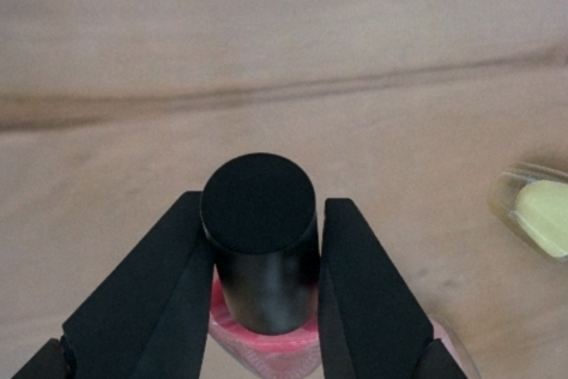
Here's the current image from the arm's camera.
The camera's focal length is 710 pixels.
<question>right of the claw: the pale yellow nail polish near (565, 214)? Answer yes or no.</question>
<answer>Yes.</answer>
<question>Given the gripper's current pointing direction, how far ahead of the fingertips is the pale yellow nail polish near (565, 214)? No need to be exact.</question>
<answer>About 0.07 m.</answer>
